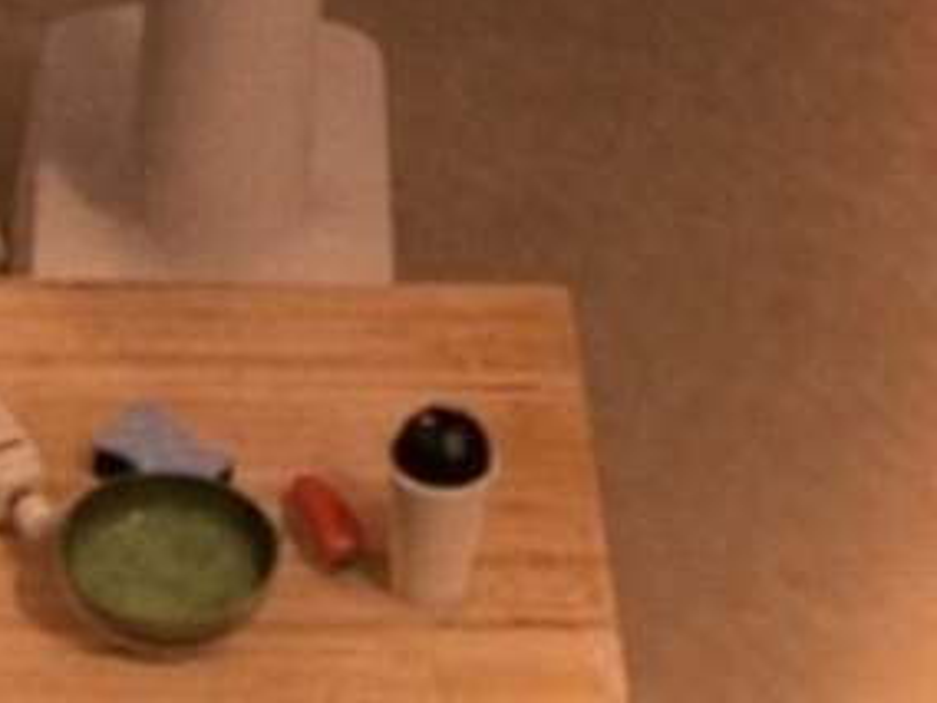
Would a 0.1 m slot accommodate the green bowl widthwise? True or false?
Answer:
False.
